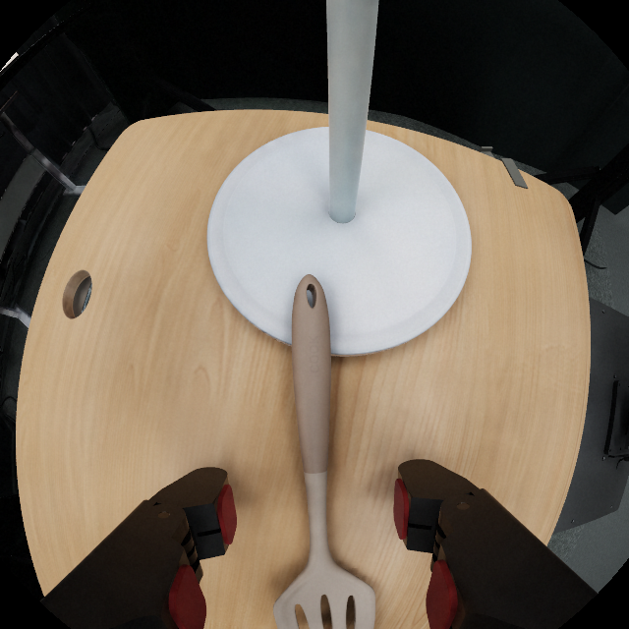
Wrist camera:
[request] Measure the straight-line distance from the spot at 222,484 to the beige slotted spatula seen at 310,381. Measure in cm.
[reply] 8.0 cm
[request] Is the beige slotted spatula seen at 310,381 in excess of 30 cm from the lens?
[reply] No
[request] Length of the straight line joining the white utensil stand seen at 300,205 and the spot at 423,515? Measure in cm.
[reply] 21.3 cm
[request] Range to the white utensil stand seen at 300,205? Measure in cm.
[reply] 19.5 cm
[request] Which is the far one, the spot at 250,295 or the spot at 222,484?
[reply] The spot at 250,295
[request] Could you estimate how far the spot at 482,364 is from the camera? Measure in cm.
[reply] 17.5 cm
